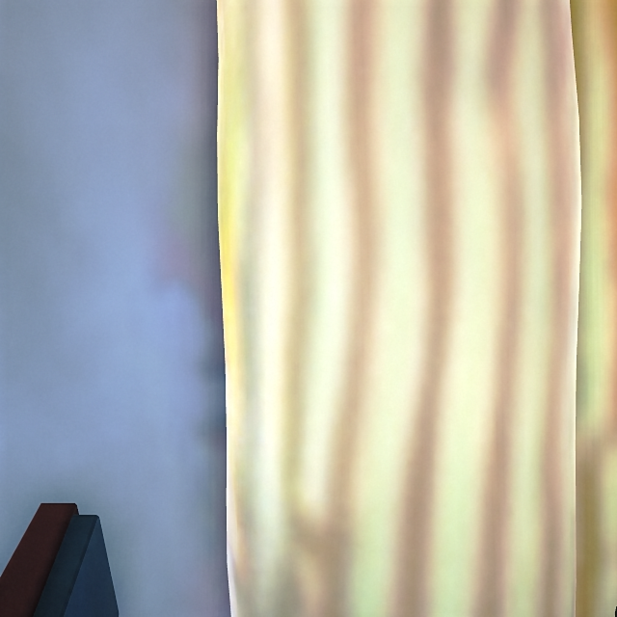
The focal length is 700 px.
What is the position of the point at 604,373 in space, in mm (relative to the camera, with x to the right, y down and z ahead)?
(46, 10, 109)

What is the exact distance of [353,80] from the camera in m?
0.079

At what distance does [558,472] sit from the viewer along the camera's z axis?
8.6cm

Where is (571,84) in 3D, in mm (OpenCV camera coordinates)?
(33, -28, 88)

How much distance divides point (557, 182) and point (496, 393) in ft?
0.086

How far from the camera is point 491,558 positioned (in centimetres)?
8.0

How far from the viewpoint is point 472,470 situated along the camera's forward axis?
0.080 metres

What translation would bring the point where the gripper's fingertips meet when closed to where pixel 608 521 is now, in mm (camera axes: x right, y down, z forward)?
(40, 5, 15)

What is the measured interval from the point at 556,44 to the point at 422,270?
33mm

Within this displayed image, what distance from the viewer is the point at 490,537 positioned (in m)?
0.080

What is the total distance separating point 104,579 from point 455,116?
7.0 cm

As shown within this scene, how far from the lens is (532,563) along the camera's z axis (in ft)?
0.270

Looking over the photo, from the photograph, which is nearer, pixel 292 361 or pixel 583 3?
pixel 292 361

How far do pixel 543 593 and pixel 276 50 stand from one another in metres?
0.072

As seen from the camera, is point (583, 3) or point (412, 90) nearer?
point (412, 90)

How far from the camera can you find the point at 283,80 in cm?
8.3

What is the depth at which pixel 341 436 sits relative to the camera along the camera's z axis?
82mm

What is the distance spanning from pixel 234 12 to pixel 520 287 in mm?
49

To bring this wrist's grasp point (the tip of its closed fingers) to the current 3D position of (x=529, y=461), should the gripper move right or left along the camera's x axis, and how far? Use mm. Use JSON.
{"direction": "right", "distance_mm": 18}

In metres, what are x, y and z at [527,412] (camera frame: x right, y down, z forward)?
(0.026, 0.012, 0.082)

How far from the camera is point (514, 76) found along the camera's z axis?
0.080 metres

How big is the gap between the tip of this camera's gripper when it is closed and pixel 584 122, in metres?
0.069

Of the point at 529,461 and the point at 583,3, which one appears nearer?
the point at 529,461

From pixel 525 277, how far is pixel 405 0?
0.034 m
